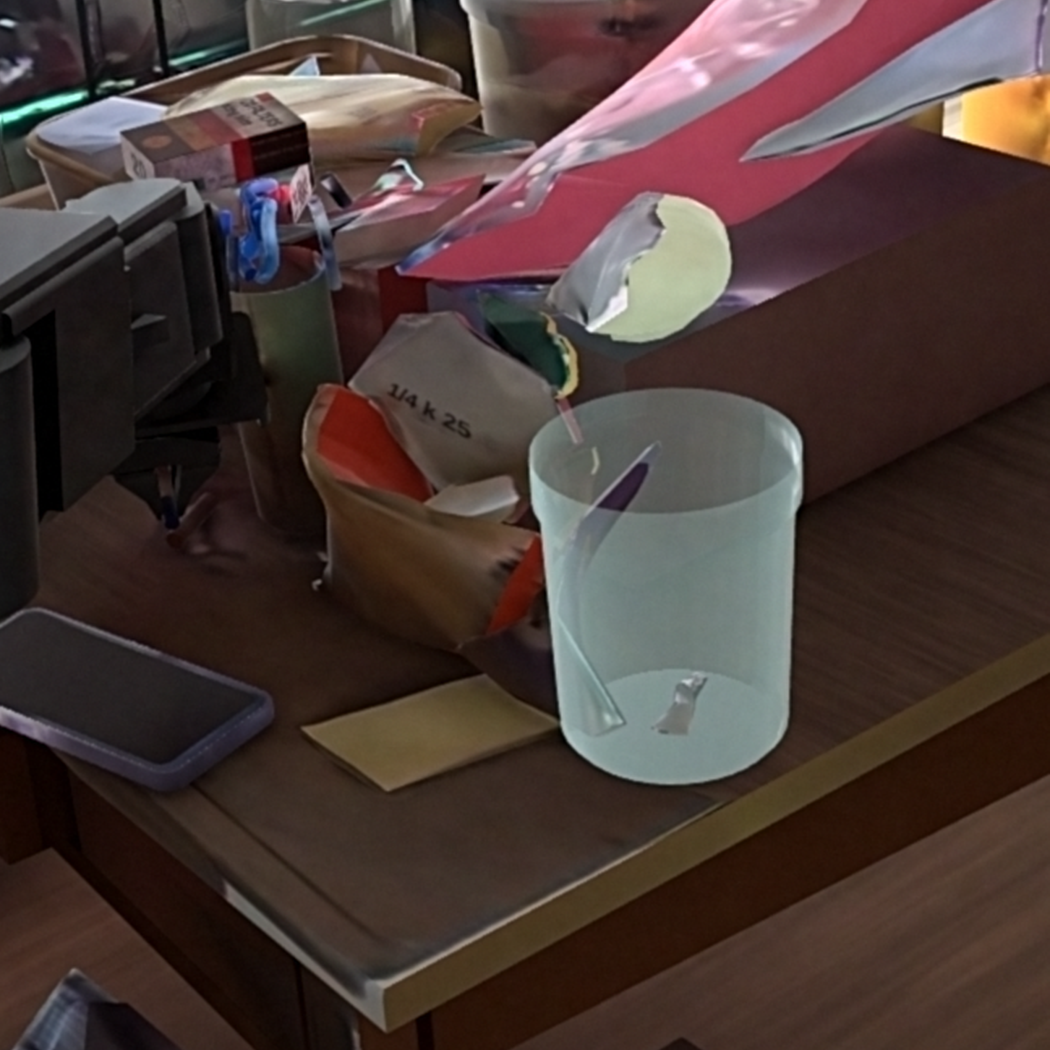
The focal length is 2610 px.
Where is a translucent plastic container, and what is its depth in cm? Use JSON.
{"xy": [624, 598], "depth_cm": 110.0}
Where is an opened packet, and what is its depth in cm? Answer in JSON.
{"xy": [460, 546], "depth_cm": 120.8}
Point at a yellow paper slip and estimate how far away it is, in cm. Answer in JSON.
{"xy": [363, 736], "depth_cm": 120.5}
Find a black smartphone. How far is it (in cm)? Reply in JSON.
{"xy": [64, 661], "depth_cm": 127.6}
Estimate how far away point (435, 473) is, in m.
1.29
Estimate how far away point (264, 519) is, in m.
1.39
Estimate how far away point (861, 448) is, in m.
1.36
